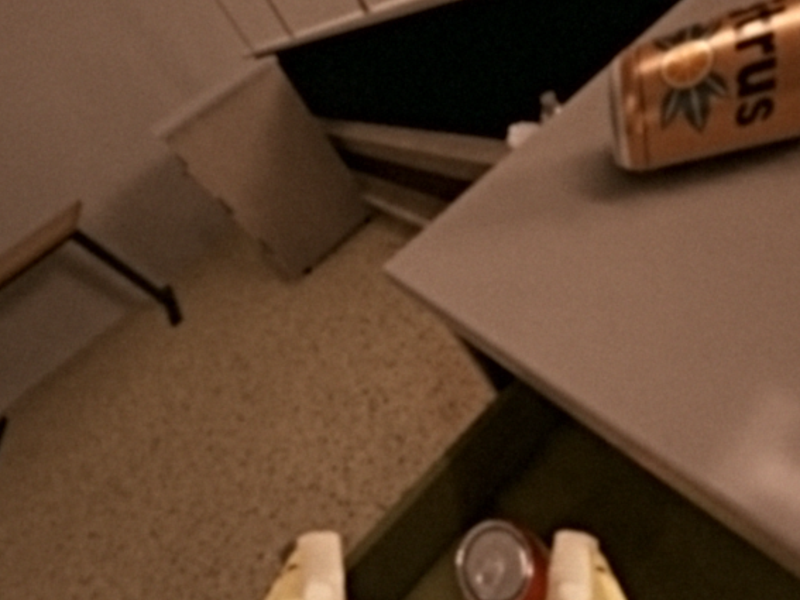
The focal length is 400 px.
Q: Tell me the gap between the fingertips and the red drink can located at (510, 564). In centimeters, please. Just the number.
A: 11.9
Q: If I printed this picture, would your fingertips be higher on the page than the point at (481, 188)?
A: no
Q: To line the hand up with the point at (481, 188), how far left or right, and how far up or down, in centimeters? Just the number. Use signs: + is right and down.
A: 2.5, -22.5
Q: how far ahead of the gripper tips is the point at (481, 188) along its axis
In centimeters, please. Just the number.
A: 9.7
